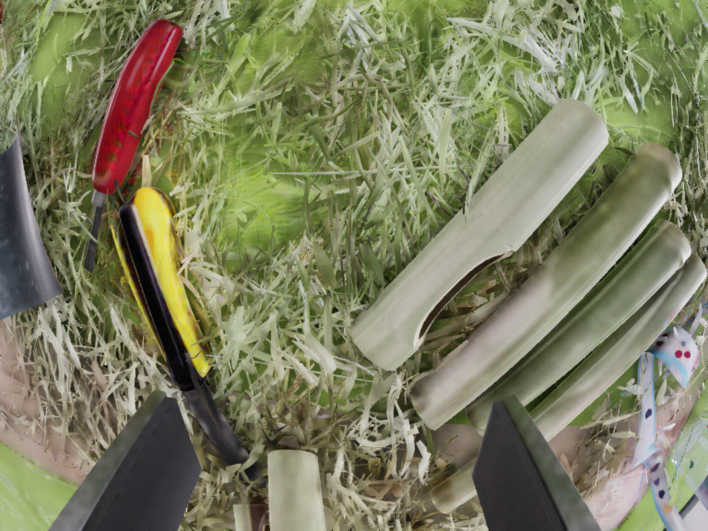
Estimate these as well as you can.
1. In this image, which is closer: the point at 187,477 or the point at 571,267?
the point at 187,477
2. the depth at the pale green bamboo tube near 385,342?
about 168 millimeters
3. does the point at 368,248 exceed 410 millimeters in distance from the camera
Return a boolean.
false
4. Distance from camera: which is greater, the point at 420,245 or the point at 98,362?
the point at 98,362
5. Depth to the point at 473,78, please.
about 164 millimeters
6. How much distance separates the camera from the point at 199,62?
about 156 millimeters
7. Now find how far the pale green bamboo tube near 385,342 is from the point at 199,62.
about 175 millimeters
